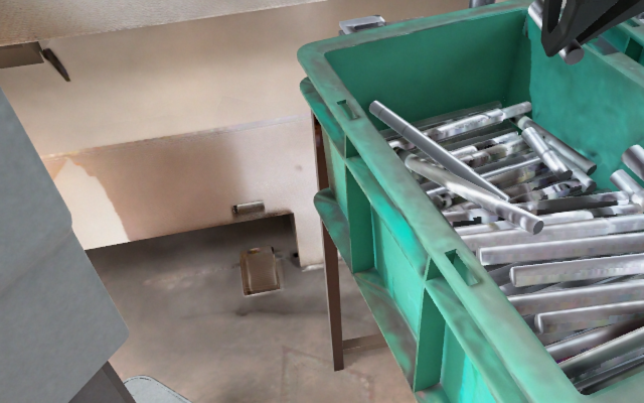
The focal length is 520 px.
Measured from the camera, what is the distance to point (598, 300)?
0.280 meters

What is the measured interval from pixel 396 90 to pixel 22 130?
0.281 m

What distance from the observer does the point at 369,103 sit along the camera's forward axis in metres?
0.431

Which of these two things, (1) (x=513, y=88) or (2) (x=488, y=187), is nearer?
(2) (x=488, y=187)

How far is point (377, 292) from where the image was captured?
412 mm

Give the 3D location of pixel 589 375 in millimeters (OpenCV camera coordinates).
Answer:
(125, 81, 245)

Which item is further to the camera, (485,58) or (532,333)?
(485,58)

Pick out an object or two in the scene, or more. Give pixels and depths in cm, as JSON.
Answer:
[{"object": "metal rod", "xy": [618, 177], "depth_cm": 34.2}, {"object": "silver metal cylinder", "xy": [531, 140], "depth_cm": 39.0}]

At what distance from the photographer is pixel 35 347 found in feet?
1.007

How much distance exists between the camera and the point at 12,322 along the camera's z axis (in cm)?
28.8

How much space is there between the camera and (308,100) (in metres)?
0.392

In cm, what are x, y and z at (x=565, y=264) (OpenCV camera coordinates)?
(13.3, 3.5, 28.6)

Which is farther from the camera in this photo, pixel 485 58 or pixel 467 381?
pixel 485 58

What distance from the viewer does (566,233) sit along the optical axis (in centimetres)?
30.7

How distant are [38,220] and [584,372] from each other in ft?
0.915

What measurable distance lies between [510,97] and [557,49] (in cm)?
17.1

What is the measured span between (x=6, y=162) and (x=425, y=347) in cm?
24.7

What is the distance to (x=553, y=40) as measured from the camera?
0.988ft
